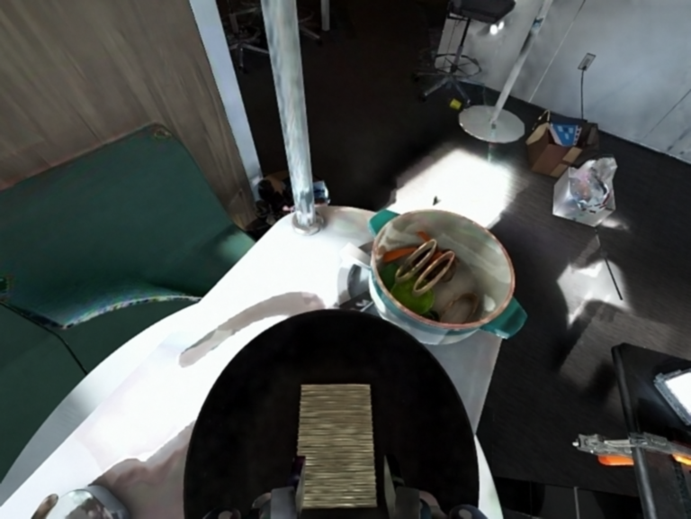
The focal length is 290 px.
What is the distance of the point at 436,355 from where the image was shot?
11.52 inches

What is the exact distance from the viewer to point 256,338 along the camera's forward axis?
0.204 metres

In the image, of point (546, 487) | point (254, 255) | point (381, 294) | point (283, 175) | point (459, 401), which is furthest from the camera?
point (283, 175)

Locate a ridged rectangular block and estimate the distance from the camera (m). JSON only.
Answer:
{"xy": [346, 432], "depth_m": 0.224}

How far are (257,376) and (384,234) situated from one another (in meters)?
0.167

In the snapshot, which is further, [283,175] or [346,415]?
[283,175]

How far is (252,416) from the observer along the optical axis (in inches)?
8.70

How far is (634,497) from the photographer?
53.7 centimetres

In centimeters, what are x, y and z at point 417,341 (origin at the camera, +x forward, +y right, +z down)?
(20.6, 5.1, 5.9)

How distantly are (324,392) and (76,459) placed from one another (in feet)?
0.692

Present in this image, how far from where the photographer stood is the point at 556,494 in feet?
2.365

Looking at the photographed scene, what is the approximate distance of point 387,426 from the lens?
0.230 metres

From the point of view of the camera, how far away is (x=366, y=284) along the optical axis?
337 mm

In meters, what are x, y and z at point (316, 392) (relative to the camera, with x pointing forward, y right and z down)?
(0.237, -0.024, 0.110)

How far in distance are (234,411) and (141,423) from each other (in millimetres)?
113

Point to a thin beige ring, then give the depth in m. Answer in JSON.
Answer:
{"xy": [433, 241], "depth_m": 0.285}

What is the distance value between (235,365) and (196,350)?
0.117m

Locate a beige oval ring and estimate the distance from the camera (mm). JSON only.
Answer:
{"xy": [417, 294], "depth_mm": 263}

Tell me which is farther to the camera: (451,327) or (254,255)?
(254,255)

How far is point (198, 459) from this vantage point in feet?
0.565
